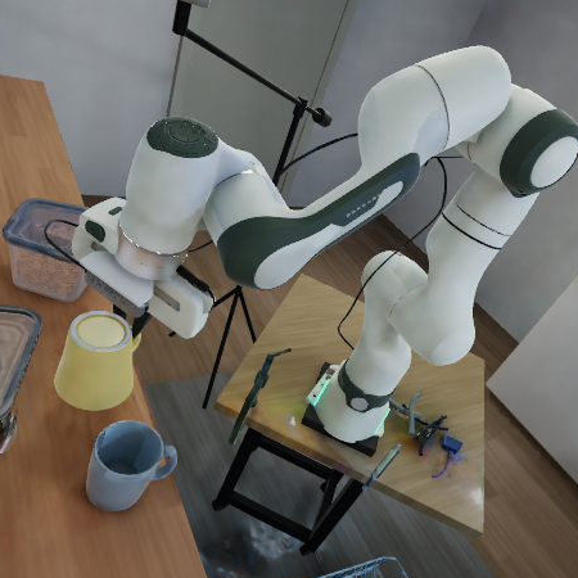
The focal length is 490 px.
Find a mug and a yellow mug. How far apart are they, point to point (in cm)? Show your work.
Mug: pixel (126, 478), depth ≈ 59.5 cm
Yellow mug: pixel (90, 348), depth ≈ 63.3 cm
Difference in the image plane ≈ 16.6 cm
Depth difference = 63.3 − 59.5 = 3.8 cm
Straight-line distance = √(difference in the image plane² + depth difference²) = √(16.6² + 3.8²) = 17.0 cm
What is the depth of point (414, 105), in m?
0.561
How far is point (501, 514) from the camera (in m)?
2.109
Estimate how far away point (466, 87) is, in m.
0.568
